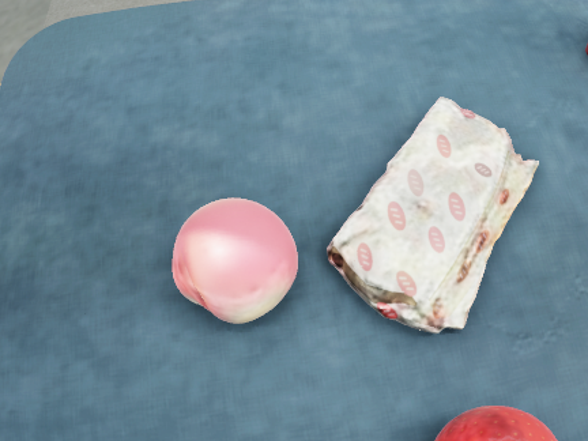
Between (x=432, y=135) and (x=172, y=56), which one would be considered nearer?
(x=432, y=135)

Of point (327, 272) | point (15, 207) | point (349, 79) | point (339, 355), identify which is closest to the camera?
point (339, 355)

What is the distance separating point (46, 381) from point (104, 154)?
6.73 inches

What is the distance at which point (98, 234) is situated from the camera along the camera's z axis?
37.5cm

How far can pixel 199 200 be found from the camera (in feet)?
1.259

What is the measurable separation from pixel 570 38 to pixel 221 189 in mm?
343

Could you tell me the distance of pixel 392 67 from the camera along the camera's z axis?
1.424 ft

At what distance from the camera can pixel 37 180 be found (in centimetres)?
40.0

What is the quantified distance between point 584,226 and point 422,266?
0.141 m

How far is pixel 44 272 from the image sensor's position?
1.194ft

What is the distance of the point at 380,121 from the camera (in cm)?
40.8

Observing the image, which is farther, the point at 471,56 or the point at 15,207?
the point at 471,56

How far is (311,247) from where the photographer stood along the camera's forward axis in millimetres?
363

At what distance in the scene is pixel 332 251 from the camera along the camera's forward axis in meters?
0.340

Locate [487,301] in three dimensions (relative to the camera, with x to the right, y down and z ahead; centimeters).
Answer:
(12.3, 5.3, 33.8)

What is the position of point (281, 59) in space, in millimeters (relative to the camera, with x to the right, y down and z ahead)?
(-13, -131, 443)

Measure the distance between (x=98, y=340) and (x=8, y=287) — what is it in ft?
0.277
